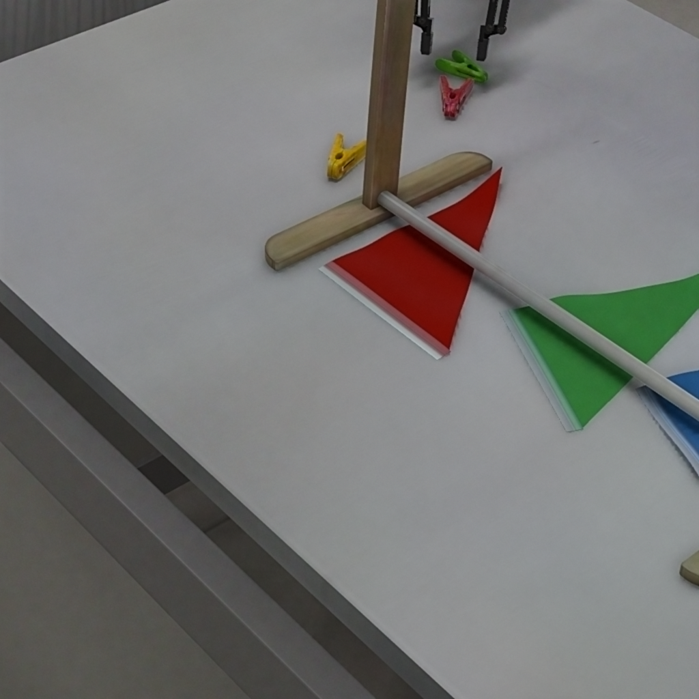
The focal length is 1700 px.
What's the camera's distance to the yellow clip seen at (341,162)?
Maybe 1.38 meters.
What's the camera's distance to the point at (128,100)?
Maybe 1.47 meters.
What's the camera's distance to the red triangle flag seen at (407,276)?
Maybe 1.29 meters.
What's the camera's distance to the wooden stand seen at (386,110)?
Maybe 1.29 meters.
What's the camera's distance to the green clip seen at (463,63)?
Maybe 1.51 meters.
